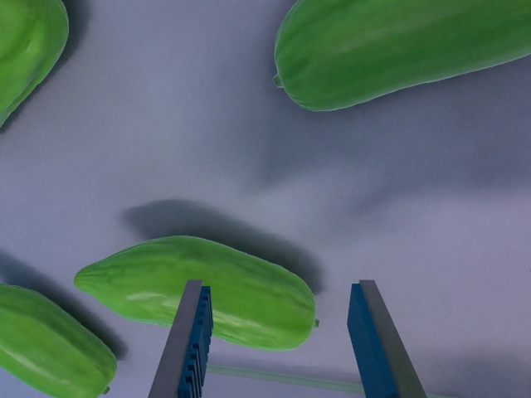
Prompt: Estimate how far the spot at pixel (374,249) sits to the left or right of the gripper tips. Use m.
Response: 0.056 m to the right

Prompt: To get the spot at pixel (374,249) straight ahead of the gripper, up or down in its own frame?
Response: down

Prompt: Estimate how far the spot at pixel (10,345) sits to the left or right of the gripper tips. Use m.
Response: 0.178 m to the left

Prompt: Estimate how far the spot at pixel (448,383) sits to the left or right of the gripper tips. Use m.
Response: 0.117 m to the right

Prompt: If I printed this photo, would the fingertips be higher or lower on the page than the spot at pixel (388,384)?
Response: higher

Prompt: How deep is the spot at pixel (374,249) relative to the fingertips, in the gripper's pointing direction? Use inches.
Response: approx. 2.6 in

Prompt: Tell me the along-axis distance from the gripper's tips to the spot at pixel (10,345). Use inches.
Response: approx. 2.7 in

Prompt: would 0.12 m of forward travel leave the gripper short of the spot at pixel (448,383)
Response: no

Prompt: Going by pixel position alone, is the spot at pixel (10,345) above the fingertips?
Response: no

